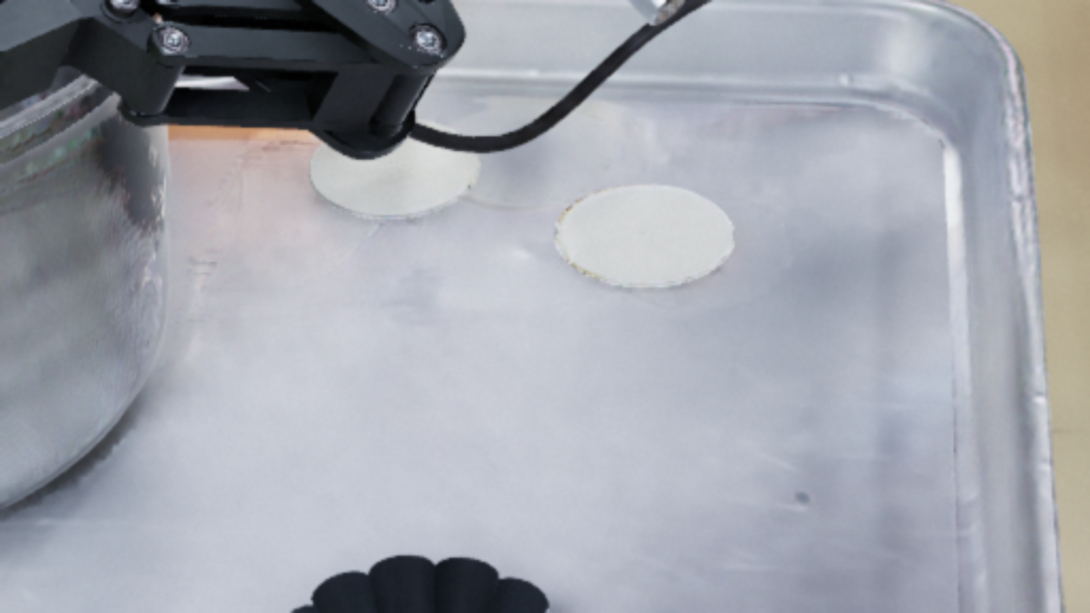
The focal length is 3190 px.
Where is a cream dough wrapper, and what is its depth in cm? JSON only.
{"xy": [637, 228], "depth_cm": 82.8}
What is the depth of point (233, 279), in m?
0.816
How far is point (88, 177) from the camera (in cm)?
70.6
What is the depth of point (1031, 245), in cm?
78.3
